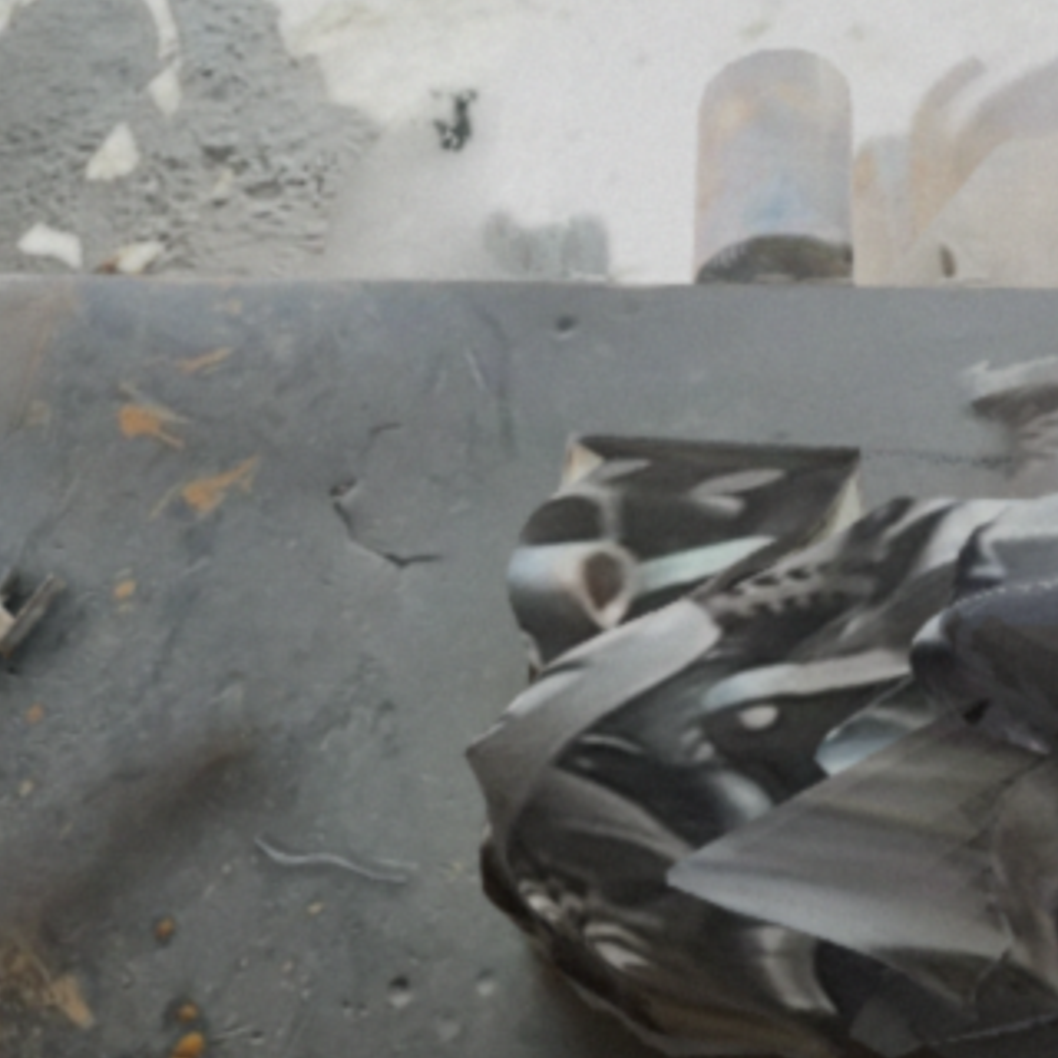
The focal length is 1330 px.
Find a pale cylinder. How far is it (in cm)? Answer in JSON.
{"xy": [745, 130], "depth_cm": 114.4}
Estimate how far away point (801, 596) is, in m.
0.463
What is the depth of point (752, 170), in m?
1.121
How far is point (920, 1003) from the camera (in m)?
0.410
